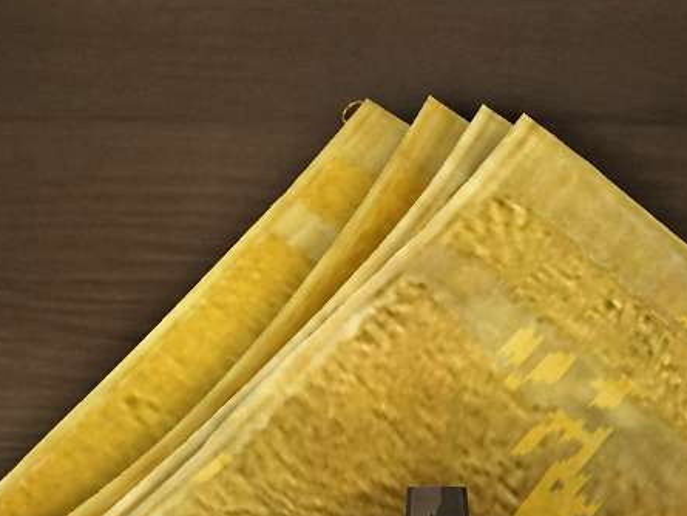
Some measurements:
Please report the distance between the lens and pixel <647, 161>. Round it. Tell me briefly.
Somewhere near 20 cm.

Which one is less deep in the scene, pixel <204, 220> or pixel <568, 363>? Tell me briefly.
Going with pixel <568, 363>.

What is the Euclidean distance between pixel <647, 161> and pixel <253, 323>? Round it. Tell me briefly.
Looks like 10 cm.

Could you estimate how far pixel <397, 422> is from the camera? Round it. Tell me briefly.
It's roughly 18 cm from the lens.

Less than 10 cm from the camera: is that where pixel <233, 289> is? (yes/no)
No

Depth estimate for pixel <90, 121>, please. Round it. Tell me briefly.
It's about 22 cm away.

What is the distance between the camera and pixel <253, 323>? Round it. Tell me briefly.
Around 20 cm.

